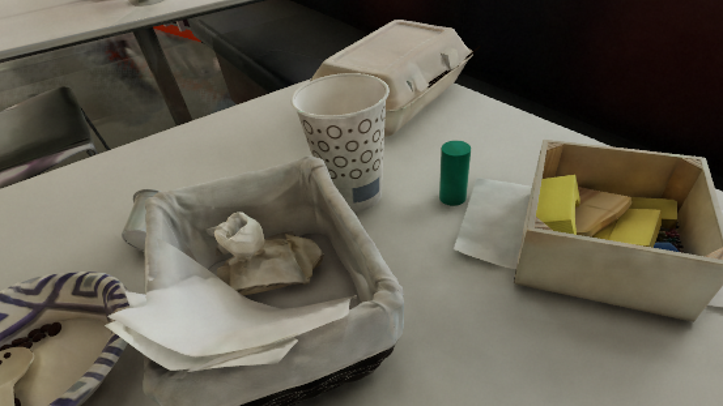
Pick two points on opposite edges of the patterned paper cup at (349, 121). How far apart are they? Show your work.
Physical span ≈ 12.7 cm
Edge pixels: (331, 75), (380, 196)
Apparent span = √((380 − 331)² + (196 − 75)²) = 131 px
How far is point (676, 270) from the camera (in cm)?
28.2
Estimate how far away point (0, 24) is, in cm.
107.6
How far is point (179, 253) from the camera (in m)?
0.285
